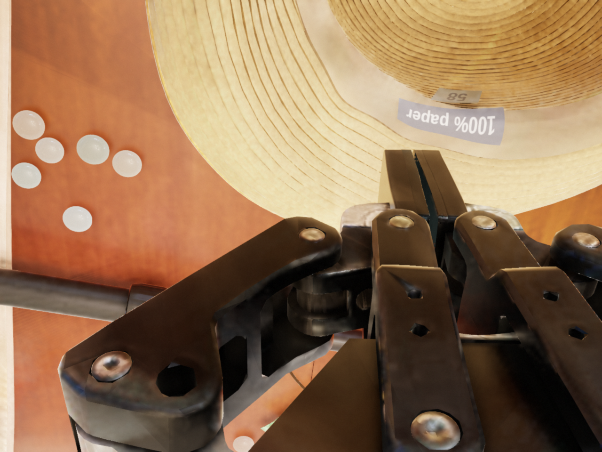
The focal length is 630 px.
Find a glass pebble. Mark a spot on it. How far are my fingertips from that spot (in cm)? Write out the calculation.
Where the fingertips would meet: at (406, 182), depth ≈ 17.2 cm
Glass pebble: at (32, 128), depth ≈ 39.0 cm
Ahead = object depth − fingertip depth = 39.0 − 17.2 = 21.8 cm
Right of the fingertips ≈ -19.4 cm
Down from the fingertips ≈ -4.8 cm
Total distance = √(ahead² + right² + down²) = √(21.8² + (-19.4)² + (-4.8)²) = 29.6 cm
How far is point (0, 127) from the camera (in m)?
0.397
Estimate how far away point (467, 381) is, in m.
0.083
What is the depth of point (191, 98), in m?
0.254
